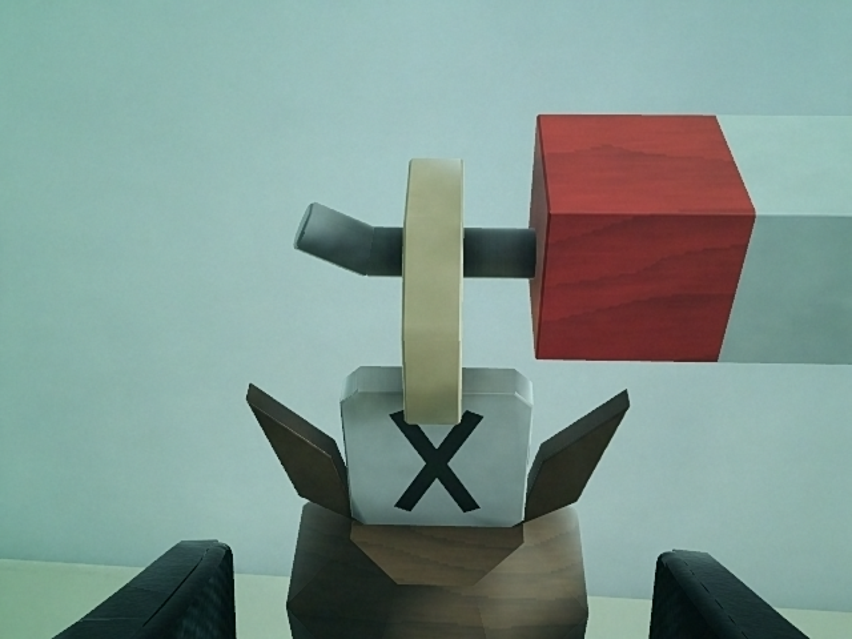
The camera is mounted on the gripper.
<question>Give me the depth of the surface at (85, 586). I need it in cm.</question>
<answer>Roughly 43.7 cm from the viewpoint.</answer>
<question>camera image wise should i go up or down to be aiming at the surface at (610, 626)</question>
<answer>Needs to go down.</answer>
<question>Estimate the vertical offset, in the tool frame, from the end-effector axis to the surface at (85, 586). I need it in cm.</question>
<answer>The gripper should go 17.7 cm down.</answer>
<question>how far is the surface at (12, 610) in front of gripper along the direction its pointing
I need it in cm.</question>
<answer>Estimated 26.2 cm.</answer>
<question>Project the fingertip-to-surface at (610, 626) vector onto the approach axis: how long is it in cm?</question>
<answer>26.0 cm from the fingertips.</answer>
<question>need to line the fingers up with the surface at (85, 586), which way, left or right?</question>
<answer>Going by the photo, left.</answer>
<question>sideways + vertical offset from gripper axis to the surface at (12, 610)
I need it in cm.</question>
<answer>It's 20.3 cm left and 18.2 cm down.</answer>
